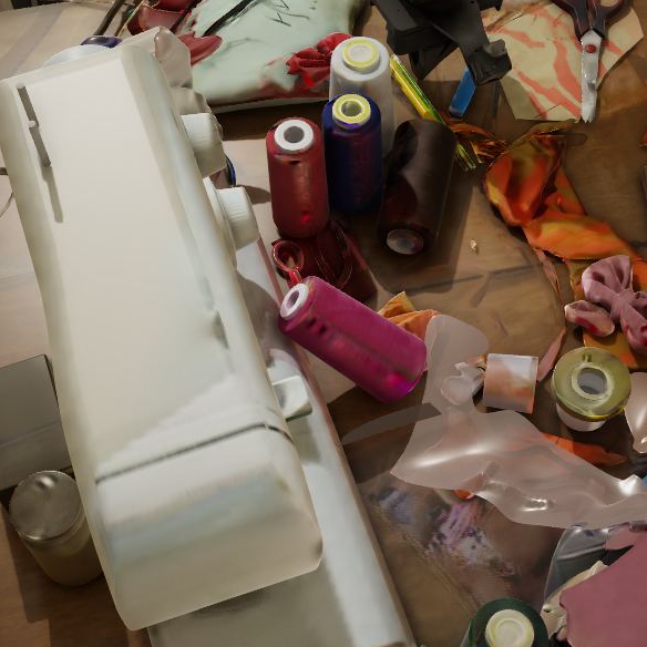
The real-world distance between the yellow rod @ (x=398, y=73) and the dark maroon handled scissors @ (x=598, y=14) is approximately 19 cm.
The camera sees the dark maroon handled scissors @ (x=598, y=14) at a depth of 114 cm.
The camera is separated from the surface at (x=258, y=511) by 64 cm.
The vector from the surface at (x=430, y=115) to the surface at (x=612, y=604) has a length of 48 cm.
